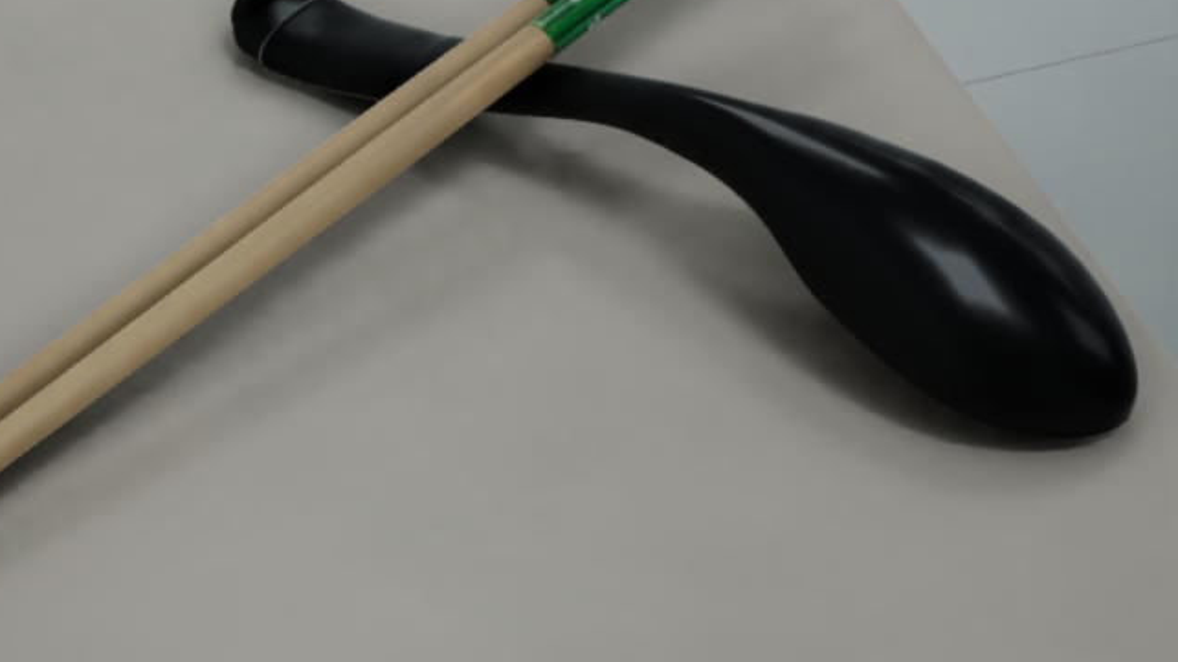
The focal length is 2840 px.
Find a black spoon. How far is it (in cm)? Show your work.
Pixel: (1028, 301)
Endpoints: (614, 71), (1133, 403)
Apparent size = √((1133 − 614)² + (403 − 71)²) = 616 px
Actual size ≈ 9.5 cm
Depth = focal length × actual size / apparent size = 2840 × 9.5 / 616 = 43.8 cm
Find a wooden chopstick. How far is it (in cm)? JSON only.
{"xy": [144, 329], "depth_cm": 41.6}
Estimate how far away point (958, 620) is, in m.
0.395
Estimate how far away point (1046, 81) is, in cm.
175.8
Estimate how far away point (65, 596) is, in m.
0.398
